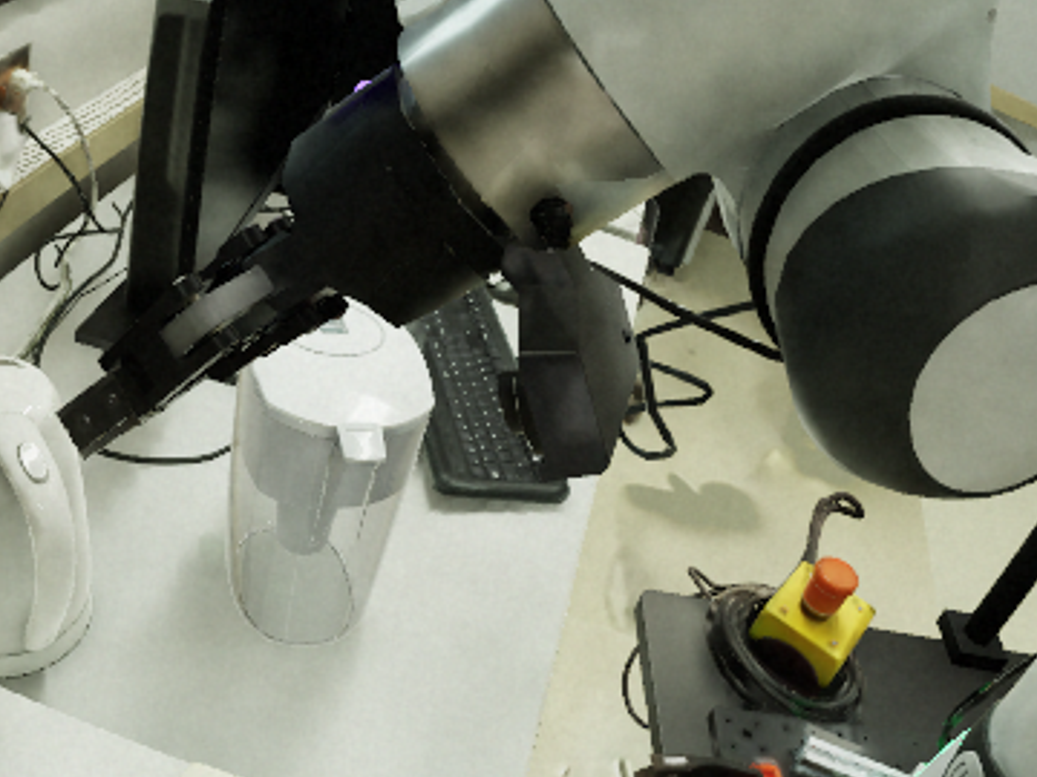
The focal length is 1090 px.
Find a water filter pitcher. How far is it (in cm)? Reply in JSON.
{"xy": [306, 548], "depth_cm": 82.6}
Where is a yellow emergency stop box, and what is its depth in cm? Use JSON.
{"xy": [819, 597], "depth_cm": 85.8}
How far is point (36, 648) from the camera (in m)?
0.800
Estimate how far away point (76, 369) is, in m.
1.120
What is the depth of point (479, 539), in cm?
109.3
